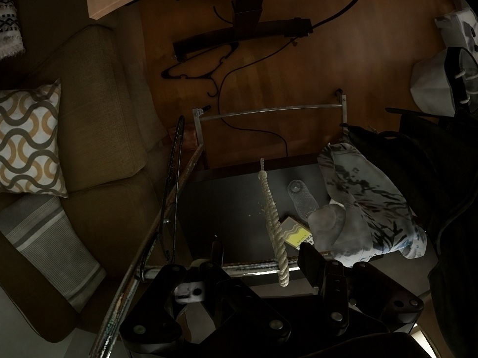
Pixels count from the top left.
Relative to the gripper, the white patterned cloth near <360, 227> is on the right.
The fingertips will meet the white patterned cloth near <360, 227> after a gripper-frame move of 17.7 cm right, 2.5 cm down and 10.1 cm forward.
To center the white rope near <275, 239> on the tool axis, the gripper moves 4.0 cm right and 3.5 cm down.
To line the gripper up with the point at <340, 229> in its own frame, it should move 15.4 cm right and 3.4 cm down.
